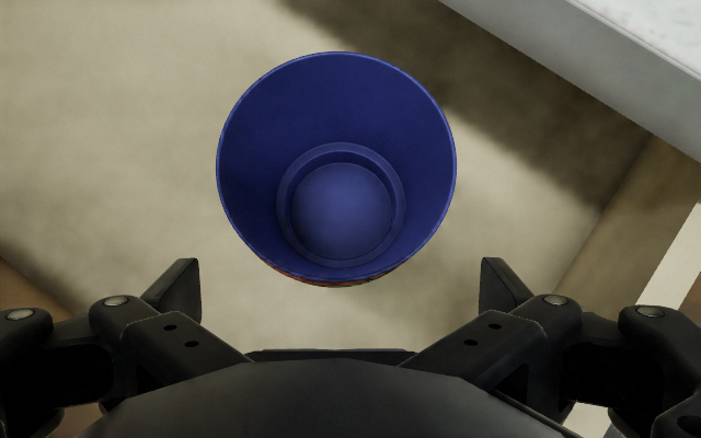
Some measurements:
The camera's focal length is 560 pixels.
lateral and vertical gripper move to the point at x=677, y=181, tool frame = 131 mm right and 25 mm up.
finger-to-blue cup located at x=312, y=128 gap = 72 mm.
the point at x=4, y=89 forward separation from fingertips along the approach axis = 138 mm.
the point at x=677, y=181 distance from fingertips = 139 mm.
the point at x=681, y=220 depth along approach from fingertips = 8 mm.
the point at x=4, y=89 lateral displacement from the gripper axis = 186 mm left.
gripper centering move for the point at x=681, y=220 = 116 mm right and 16 mm up.
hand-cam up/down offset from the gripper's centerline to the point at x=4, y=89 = 59 mm up.
